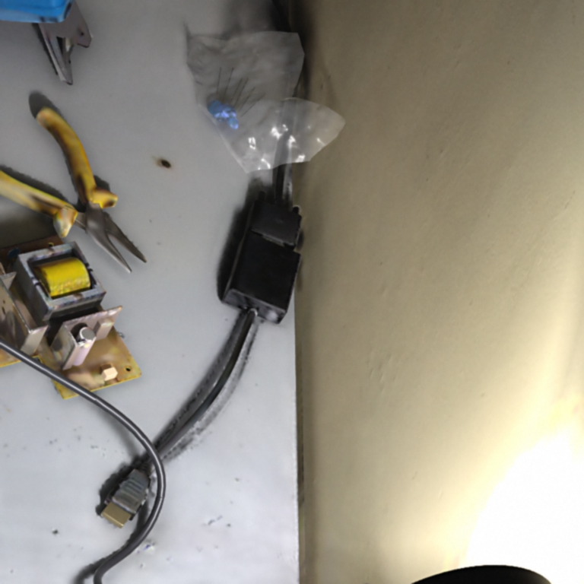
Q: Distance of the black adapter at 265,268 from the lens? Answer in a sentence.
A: It's roughly 148 centimeters from the lens.
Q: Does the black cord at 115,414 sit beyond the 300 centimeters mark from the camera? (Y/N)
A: N.
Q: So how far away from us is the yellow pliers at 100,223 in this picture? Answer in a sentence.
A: I'd say 146 centimeters.
